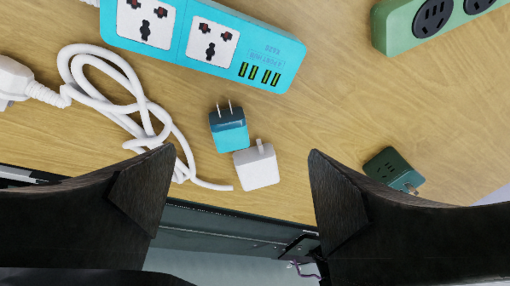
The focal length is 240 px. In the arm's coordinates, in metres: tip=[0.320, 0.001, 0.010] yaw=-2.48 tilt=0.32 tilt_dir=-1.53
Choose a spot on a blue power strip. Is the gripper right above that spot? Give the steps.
Blue power strip: pixel (244, 50)
Where the gripper would land: (226, 73)
Error right in the picture ≈ 0.016 m
Error up in the picture ≈ 0.019 m
Picture right, in the arm's axes = (cos(yaw), sin(yaw)) = (cos(-2.48), sin(-2.48)) = (-0.789, -0.614)
Picture up, in the arm's axes = (-sin(yaw), cos(yaw)) = (0.614, -0.789)
Move = error right * picture right + error up * picture up = 0.016 * (-0.789, -0.614) + 0.019 * (0.614, -0.789) = (-0.001, -0.025) m
New position = tip + move = (0.320, 0.001) + (-0.001, -0.025) = (0.319, -0.024) m
Length of the move = sqrt((-0.001)^2 + (-0.025)^2) = 0.025 m
Lined up (within 0.02 m)? 0.025 >= 0.02, so no
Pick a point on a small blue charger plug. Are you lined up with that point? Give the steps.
Small blue charger plug: pixel (227, 123)
Where the gripper would land: (226, 73)
Error right in the picture ≈ 0.000 m
Error up in the picture ≈ -0.055 m
Picture right, in the arm's axes = (cos(yaw), sin(yaw)) = (cos(-2.48), sin(-2.48)) = (-0.789, -0.614)
Picture up, in the arm's axes = (-sin(yaw), cos(yaw)) = (0.614, -0.789)
Move = error right * picture right + error up * picture up = 0.000 * (-0.789, -0.614) + (-0.055) * (0.614, -0.789) = (-0.034, 0.043) m
New position = tip + move = (0.320, 0.001) + (-0.034, 0.043) = (0.286, 0.044) m
Length of the move = sqrt((-0.034)^2 + 0.043^2) = 0.055 m
Lined up (within 0.02 m)? 0.055 >= 0.02, so no
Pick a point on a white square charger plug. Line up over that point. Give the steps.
White square charger plug: pixel (249, 169)
Where the gripper would land: (226, 73)
Error right in the picture ≈ 0.025 m
Error up in the picture ≈ -0.127 m
Picture right, in the arm's axes = (cos(yaw), sin(yaw)) = (cos(-2.48), sin(-2.48)) = (-0.789, -0.614)
Picture up, in the arm's axes = (-sin(yaw), cos(yaw)) = (0.614, -0.789)
Move = error right * picture right + error up * picture up = 0.025 * (-0.789, -0.614) + (-0.127) * (0.614, -0.789) = (-0.098, 0.085) m
New position = tip + move = (0.320, 0.001) + (-0.098, 0.085) = (0.222, 0.086) m
Length of the move = sqrt((-0.098)^2 + 0.085^2) = 0.130 m
Lined up before the move (within 0.02 m)? 0.130 >= 0.02, so no
